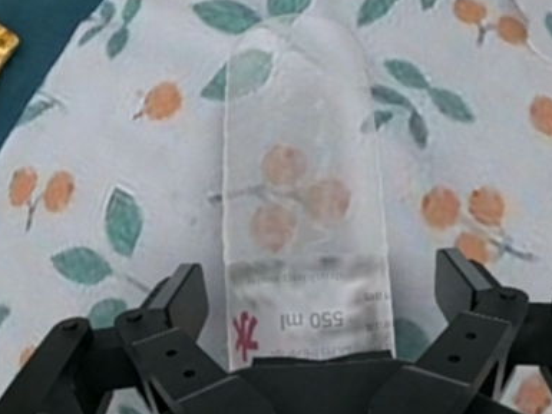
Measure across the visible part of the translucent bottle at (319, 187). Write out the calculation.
Physical size ~ 5.7 cm
Opposite edges: (222, 194), (381, 184)
Size in the image = sqrt((381 - 222)**2 + (194 - 184)**2) = 159 px
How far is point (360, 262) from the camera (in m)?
0.131
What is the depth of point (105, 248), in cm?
18.8
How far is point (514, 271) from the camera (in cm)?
18.7
